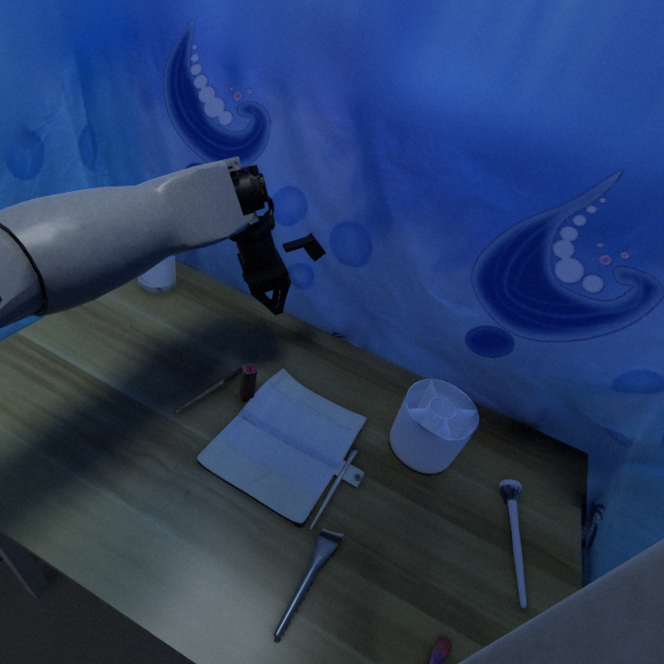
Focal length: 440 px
How far are the white round brush holder near (424, 437) and the silver flat top brush near (331, 538) from each other? In cm, please. A rough figure will do.
20 centimeters
The silver flat top brush near (331, 538) — depth? In cm, please. A rough figure will do.
61 centimeters
How much depth separates the white brush wrap near (282, 454) from the surface at (61, 583)? In cm, please. A rough figure will do.
43 centimeters
what is distance of the white round brush holder near (424, 437) to the camera
In cm, please. A rough figure will do.
67 centimeters
What is the Euclidean distance between the surface at (61, 583) and the surface at (404, 446)? In cm, please. A rough figure will do.
104 centimeters
